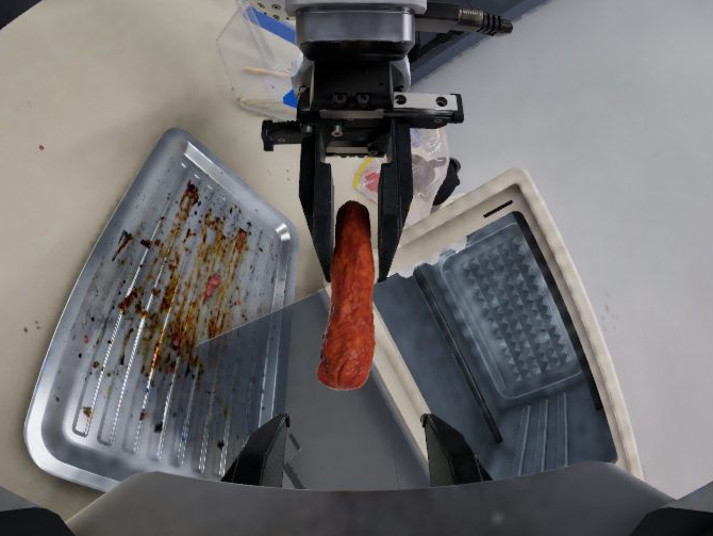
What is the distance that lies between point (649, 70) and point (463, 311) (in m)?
0.779

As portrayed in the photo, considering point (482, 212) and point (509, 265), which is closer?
point (482, 212)

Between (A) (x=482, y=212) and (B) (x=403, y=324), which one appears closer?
(A) (x=482, y=212)

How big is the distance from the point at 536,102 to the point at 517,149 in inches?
5.97

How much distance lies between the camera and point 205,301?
0.684 feet

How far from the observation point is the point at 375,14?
105mm

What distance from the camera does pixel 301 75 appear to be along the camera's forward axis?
0.170 meters

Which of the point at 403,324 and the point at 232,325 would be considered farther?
the point at 403,324

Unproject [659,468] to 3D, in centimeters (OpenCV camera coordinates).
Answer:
(46.0, 31.0, 38.5)

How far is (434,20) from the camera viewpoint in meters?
0.116

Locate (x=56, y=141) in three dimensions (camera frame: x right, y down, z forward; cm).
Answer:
(-17.4, -7.2, 16.1)

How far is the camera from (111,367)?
0.471 feet

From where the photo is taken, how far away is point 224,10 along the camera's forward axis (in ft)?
1.266

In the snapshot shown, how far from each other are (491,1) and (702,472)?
1.393 meters

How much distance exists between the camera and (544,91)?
31.24 inches

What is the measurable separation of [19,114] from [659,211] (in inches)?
33.07

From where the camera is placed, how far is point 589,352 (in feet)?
0.686
